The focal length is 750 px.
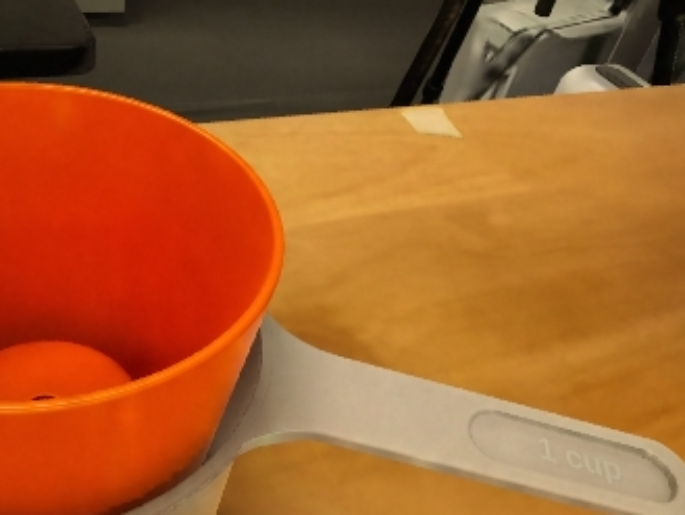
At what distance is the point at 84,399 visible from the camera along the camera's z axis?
0.087 m

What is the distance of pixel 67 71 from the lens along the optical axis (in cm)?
37.6

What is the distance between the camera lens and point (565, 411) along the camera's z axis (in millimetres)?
230

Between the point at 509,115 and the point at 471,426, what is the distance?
0.264 m

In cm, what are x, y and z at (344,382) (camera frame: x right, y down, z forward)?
(0.0, 2.3, 13.8)

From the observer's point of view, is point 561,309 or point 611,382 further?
point 561,309

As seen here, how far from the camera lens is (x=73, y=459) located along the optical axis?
0.312 feet

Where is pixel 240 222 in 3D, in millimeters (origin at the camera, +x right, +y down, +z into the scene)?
(-19, -6, 134)

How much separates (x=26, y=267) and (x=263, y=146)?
0.158 m

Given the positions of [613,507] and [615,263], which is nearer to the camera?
[613,507]

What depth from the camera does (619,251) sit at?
305 mm

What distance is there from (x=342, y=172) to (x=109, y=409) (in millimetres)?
222

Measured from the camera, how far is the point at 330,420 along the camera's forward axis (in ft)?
0.427

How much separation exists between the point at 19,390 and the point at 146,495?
0.146 feet

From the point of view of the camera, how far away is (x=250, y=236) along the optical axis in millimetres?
131

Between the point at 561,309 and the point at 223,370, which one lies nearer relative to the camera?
the point at 223,370

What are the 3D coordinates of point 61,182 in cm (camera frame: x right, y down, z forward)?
(-5.7, -1.5, 14.8)

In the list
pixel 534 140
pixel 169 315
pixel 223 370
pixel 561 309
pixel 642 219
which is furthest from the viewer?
pixel 534 140

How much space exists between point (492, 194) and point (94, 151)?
0.204 m

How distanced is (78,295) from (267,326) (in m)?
0.049

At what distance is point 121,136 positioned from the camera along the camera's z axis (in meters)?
0.143

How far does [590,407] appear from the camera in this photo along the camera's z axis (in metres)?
0.234

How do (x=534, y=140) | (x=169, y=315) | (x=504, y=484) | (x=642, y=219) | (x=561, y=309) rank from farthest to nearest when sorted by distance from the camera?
(x=534, y=140) > (x=642, y=219) > (x=561, y=309) > (x=169, y=315) > (x=504, y=484)
